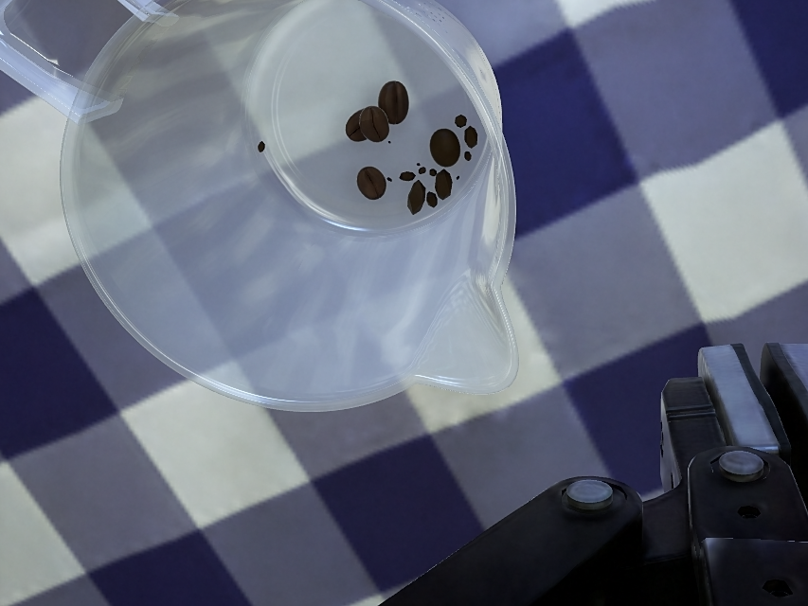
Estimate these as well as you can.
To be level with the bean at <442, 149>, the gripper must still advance 10.8 cm.
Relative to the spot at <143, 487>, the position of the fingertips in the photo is higher.
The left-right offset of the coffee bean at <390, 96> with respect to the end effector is 7.1 cm to the left.
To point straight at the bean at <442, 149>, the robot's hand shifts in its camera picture up.
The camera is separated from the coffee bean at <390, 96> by 26.0 cm.
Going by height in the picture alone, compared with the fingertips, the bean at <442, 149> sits higher.
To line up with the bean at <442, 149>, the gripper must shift left.
